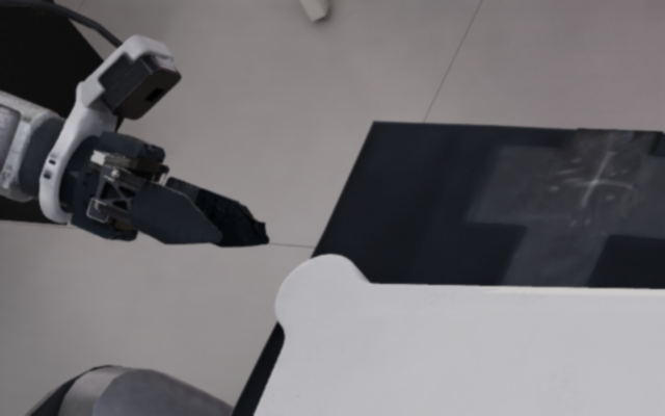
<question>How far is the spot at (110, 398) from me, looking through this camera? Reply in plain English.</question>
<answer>The camera is 184 centimeters from the spot at (110, 398).</answer>
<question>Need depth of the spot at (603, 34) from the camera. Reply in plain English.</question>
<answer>The depth is 286 centimeters.</answer>
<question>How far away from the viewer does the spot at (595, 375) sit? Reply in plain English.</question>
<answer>About 149 centimeters.</answer>
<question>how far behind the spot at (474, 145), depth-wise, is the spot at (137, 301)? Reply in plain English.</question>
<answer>By about 125 centimeters.</answer>
